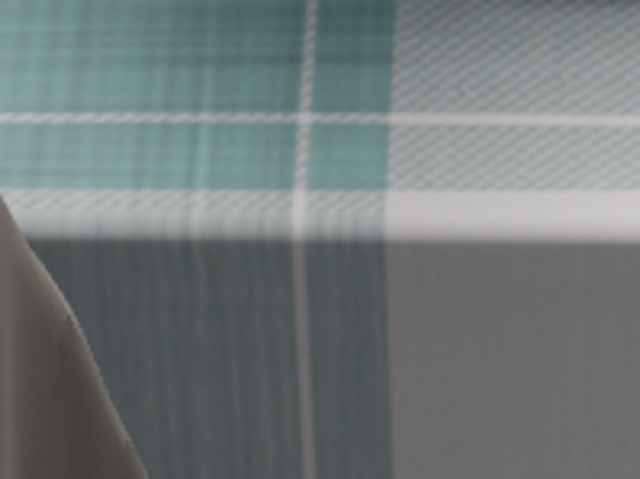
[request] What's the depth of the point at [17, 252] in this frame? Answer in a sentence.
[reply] It's about 67.8 cm away.
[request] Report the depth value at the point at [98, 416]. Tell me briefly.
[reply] 70.3 cm from the camera.
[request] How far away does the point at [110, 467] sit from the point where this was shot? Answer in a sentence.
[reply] Its depth is about 70.4 cm.
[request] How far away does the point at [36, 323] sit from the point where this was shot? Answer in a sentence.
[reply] The depth is 68.2 cm.
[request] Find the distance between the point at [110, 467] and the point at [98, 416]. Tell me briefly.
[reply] Around 0.6 cm, point to point.
